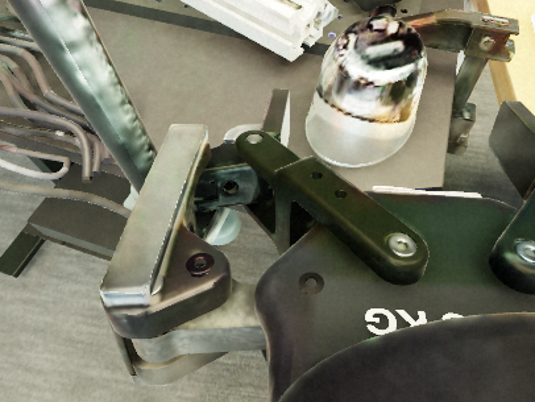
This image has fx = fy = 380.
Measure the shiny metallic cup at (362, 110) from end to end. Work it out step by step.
Physical size ≈ 9.7 cm
Opposite edges: (346, 167), (390, 17)
Size in the image = √((390 − 346)² + (167 − 17)²) = 156 px
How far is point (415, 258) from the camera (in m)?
0.074
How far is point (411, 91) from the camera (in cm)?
21.5
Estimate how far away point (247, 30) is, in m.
0.290
